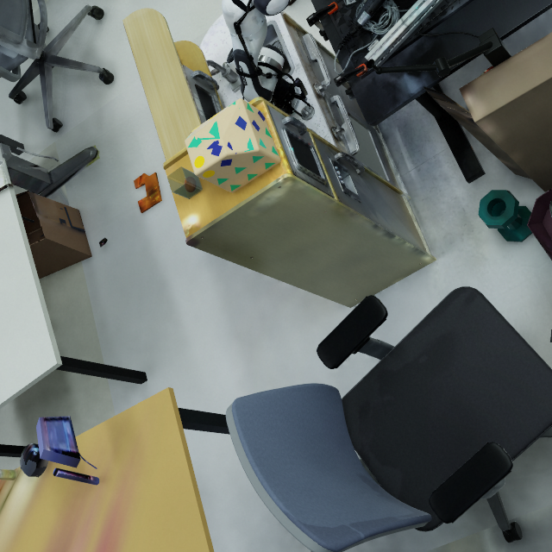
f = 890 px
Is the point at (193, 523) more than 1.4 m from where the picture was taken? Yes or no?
Yes

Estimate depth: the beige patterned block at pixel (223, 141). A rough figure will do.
Approx. 2.4 m

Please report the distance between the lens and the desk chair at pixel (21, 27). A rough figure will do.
Approx. 4.0 m

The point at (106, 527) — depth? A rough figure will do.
Approx. 2.6 m

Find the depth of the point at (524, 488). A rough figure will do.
Approx. 2.9 m

